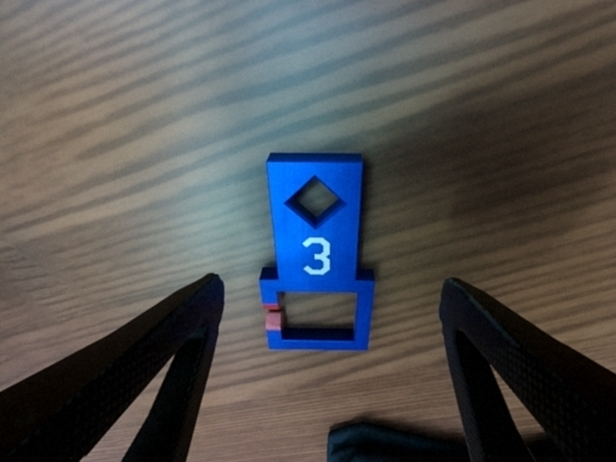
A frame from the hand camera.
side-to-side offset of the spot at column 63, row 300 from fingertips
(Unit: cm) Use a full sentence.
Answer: To line the gripper up with the spot at column 63, row 300, it needs to move 11 centimeters to the left.
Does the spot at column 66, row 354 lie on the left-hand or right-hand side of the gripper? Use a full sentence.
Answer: With respect to the fingers, the spot at column 66, row 354 is located on the left.
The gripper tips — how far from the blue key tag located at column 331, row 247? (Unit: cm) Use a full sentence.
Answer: The blue key tag located at column 331, row 247 is located 2 centimeters from the end effector's fingertips.
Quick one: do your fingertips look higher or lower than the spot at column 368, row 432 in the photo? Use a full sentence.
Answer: In the photo, the fingertips appear higher than the spot at column 368, row 432.
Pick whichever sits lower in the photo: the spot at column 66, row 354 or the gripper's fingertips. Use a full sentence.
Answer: The spot at column 66, row 354 is lower in the photo.
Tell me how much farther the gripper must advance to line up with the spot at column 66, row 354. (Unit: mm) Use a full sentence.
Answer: The fingertips would draw even with the spot at column 66, row 354 after a forward move of 27 millimeters.
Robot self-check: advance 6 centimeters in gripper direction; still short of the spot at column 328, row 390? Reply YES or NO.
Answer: NO
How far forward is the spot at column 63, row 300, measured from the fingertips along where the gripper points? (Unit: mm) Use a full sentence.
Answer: Counting only the direction the gripper points, the spot at column 63, row 300 is ahead of the jaw tips by 27 millimeters.
